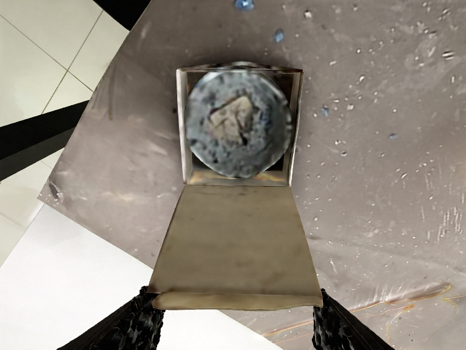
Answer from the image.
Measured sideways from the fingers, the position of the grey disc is 0.1 centimeters right.
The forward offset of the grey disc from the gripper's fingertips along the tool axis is 5.4 centimeters.
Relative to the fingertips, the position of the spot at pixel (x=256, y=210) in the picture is higher.
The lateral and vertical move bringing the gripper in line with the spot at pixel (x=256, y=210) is 0.8 centimeters right and 2.5 centimeters up.
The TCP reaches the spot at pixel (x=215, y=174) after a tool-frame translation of 1.3 centimeters left, 3.2 centimeters up and 5.4 centimeters forward.
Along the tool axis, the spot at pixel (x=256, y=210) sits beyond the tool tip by 2.4 centimeters.
